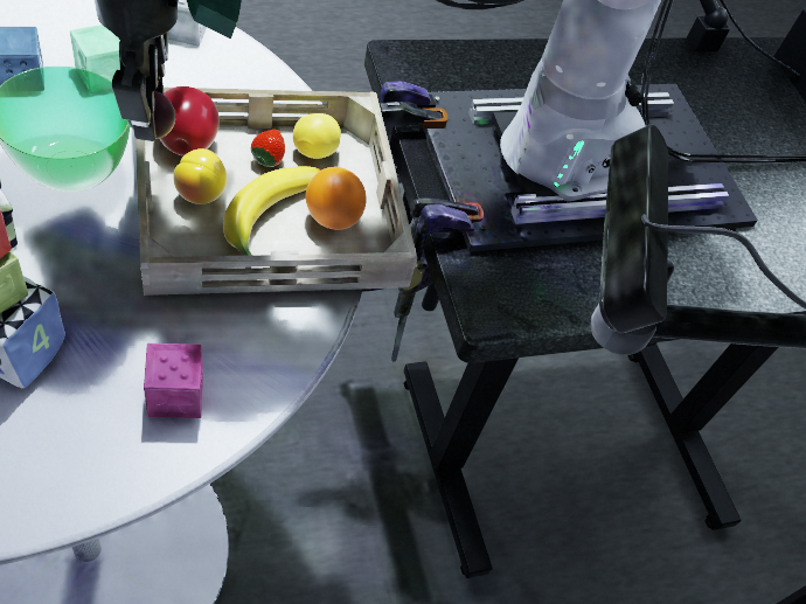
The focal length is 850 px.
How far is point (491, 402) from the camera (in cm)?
180.6
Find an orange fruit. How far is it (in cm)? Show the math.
Position in the image: (326, 206)
Edge pixels: (314, 176), (358, 220)
Apparent size = sqrt((358 - 314)^2 + (220 - 176)^2) = 62 px
Real size: about 7.1 cm
Depth = focal length * real size / apparent size = 850 * 7.1 / 62 = 97.3 cm
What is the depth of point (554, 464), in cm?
219.0
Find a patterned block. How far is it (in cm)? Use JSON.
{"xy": [18, 362], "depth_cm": 81.6}
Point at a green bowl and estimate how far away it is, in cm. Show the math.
Position in the image: (48, 104)
Edge pixels: (36, 68), (86, 189)
Apparent size = sqrt((86 - 36)^2 + (189 - 68)^2) = 131 px
Real size: about 15.2 cm
Depth = focal length * real size / apparent size = 850 * 15.2 / 131 = 98.6 cm
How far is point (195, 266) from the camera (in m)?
0.912
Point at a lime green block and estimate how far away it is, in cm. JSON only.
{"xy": [4, 290], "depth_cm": 78.6}
